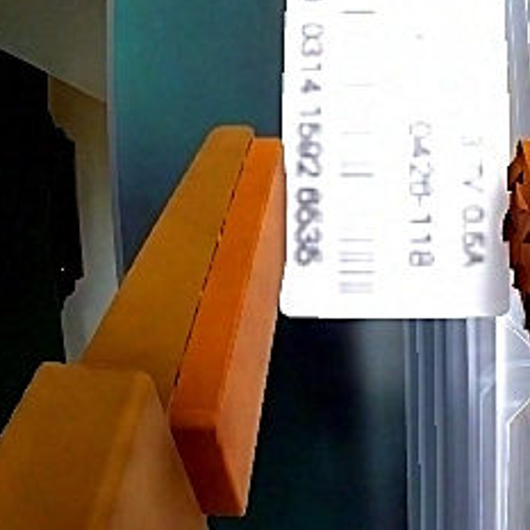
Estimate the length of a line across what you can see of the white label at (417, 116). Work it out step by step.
Real size ≈ 2.4 cm
Edge pixels: (282, 116), (506, 116)
Apparent size = 506 - 282 = 224 px
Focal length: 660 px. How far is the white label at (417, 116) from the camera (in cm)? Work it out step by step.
Distance from the camera = focal length × real size / apparent size = 660 × 2.4 / 224 = 7.1 cm
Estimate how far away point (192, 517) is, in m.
0.040
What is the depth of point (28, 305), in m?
0.632
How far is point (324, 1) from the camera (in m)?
0.071
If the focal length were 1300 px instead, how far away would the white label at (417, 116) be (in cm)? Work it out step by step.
Distance from the camera = focal length × real size / apparent size = 1300 × 2.4 / 224 = 13.9 cm
